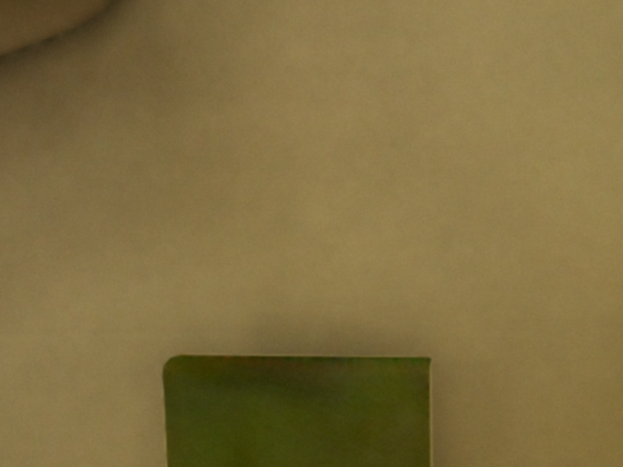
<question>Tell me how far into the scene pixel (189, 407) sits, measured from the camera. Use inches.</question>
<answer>3.5 inches.</answer>
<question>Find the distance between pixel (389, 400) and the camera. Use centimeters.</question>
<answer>9.0 centimeters.</answer>
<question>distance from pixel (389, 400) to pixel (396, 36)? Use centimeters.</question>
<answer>7.4 centimeters.</answer>
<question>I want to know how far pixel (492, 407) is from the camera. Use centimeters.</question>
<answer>12.6 centimeters.</answer>
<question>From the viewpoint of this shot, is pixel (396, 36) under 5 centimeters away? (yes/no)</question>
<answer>No.</answer>
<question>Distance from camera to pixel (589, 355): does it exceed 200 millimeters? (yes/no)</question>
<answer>No.</answer>
